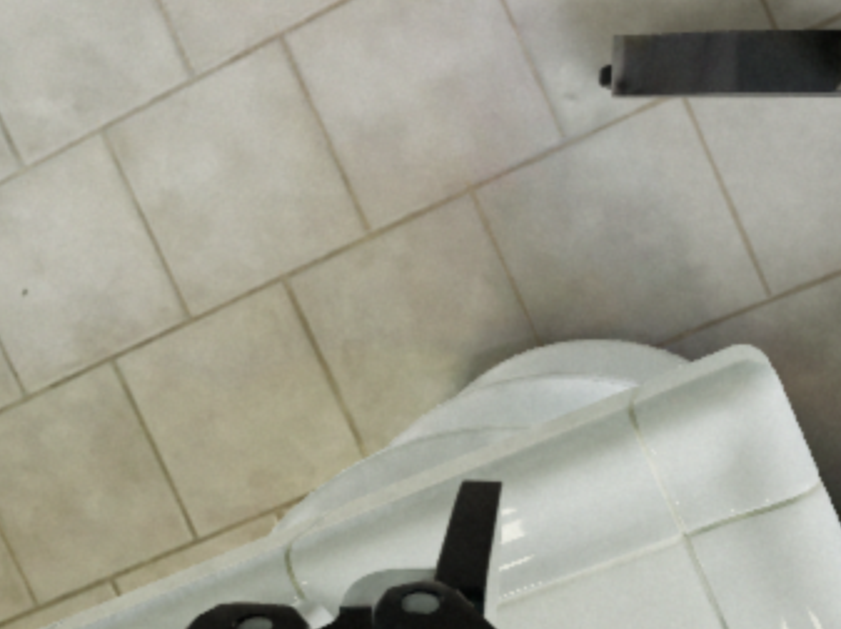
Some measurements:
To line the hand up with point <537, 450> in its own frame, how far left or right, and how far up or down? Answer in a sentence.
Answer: Move the gripper 3.7 centimetres to the left and 6.0 centimetres down.
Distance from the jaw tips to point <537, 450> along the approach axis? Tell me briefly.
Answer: 18.5 centimetres in the pointing direction.
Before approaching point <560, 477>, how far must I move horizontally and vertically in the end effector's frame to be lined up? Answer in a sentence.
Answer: The gripper should go 2.8 centimetres to the left and 6.8 centimetres down.
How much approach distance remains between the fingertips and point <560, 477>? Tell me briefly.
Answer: Approx. 17.7 centimetres.
